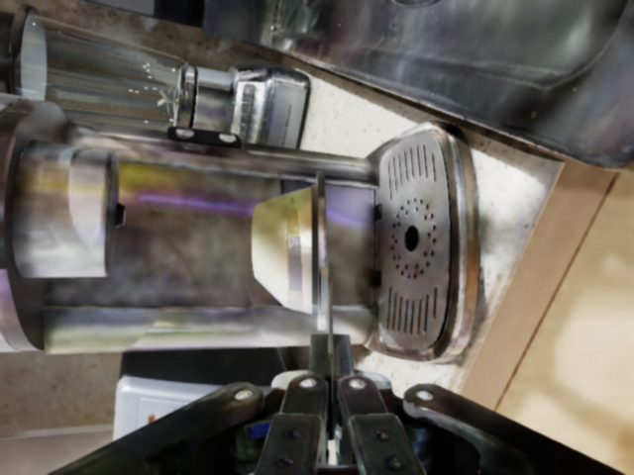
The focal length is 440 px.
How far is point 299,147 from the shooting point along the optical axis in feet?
2.035

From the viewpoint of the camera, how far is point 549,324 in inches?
14.23

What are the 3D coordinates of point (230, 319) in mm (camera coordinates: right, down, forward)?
(-61, 57, 307)

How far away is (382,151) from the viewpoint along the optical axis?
0.360m

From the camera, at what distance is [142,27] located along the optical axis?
0.672 m

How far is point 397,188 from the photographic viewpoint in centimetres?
32.9

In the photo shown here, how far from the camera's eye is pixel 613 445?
500 mm

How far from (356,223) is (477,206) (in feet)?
0.347

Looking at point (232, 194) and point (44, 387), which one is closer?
point (232, 194)

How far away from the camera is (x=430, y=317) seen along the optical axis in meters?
0.280

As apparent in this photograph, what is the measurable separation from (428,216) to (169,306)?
18.2 cm

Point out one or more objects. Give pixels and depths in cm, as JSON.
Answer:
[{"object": "coffee maker drip tray", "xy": [424, 176], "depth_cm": 29.7}]

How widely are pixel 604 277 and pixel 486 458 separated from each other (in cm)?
31.8

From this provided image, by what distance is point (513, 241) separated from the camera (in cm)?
25.8

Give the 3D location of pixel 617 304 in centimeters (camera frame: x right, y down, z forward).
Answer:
(26.0, 5.8, 37.8)

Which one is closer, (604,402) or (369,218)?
(369,218)

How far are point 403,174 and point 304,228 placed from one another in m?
0.137

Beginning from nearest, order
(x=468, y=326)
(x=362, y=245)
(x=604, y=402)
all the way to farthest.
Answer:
(x=468, y=326)
(x=362, y=245)
(x=604, y=402)
